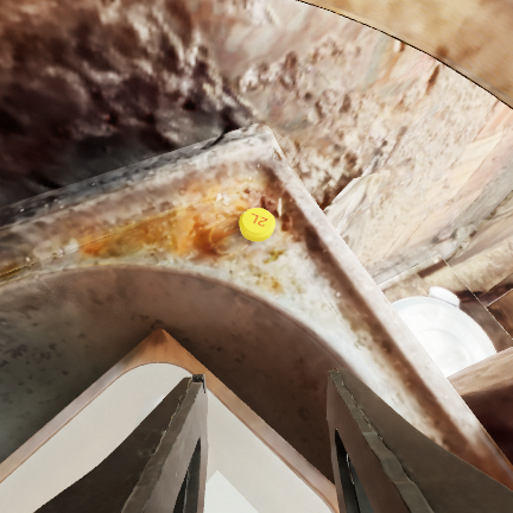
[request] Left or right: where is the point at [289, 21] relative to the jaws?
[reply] right
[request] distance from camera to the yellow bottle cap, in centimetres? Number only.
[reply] 32.2
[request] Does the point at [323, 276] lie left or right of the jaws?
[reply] right
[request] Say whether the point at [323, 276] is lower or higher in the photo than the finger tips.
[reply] Higher.
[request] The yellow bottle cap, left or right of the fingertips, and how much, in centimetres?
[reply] left by 0.2
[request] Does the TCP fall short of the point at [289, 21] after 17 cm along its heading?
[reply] Yes.
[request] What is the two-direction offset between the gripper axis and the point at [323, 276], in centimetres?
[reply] right by 5.4, down by 7.8
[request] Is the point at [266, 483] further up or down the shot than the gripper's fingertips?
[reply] Down.
